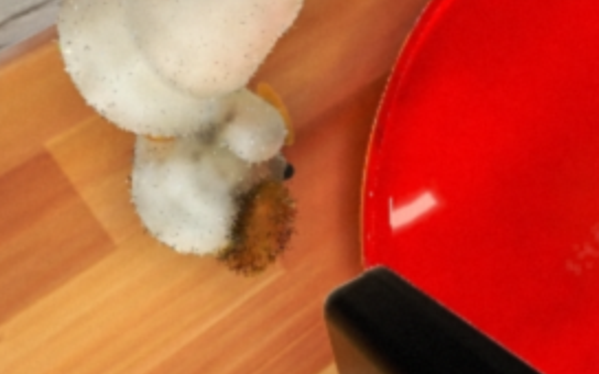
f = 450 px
The distance from the camera to the spot at (243, 295) is 117 mm.
In camera coordinates, the spot at (324, 271) has a depth of 124 mm.
The Euclidean distance from the spot at (117, 229) to the spot at (157, 163) measures 33 mm.
Measured from the camera, the spot at (106, 249) is 105 mm away.
In this image, the depth of the spot at (553, 150) is roughly 142 mm.
